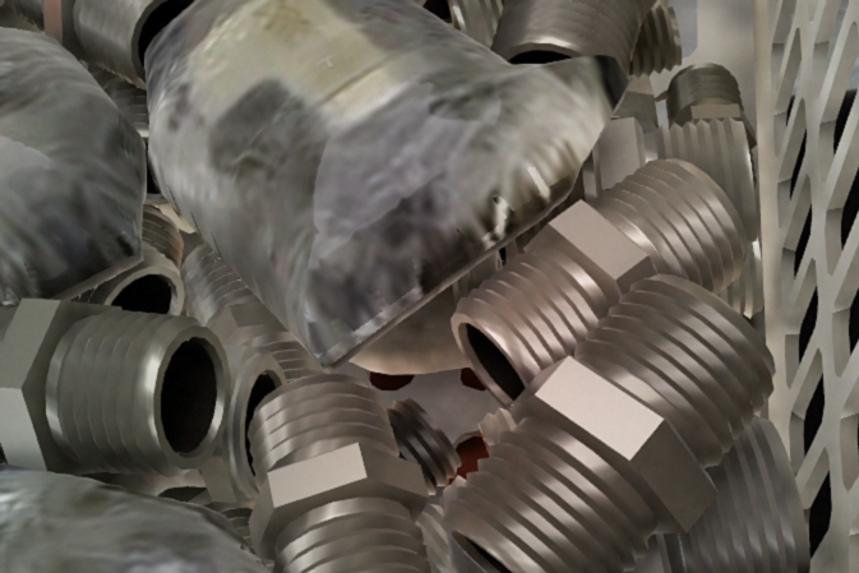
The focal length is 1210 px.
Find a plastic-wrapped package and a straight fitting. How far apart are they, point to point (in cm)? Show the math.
Plastic-wrapped package: at (361, 128), depth ≈ 15.7 cm
Straight fitting: at (125, 411), depth ≈ 14.6 cm
Gap across the image ≈ 4.6 cm
Depth gap = 15.7 - 14.6 = 1.1 cm
Distance = √(gap across the image² + depth gap²) = √(4.6² + 1.1²) = 4.7 cm
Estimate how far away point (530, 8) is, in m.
0.185
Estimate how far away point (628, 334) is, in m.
0.135
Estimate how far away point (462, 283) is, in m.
0.201
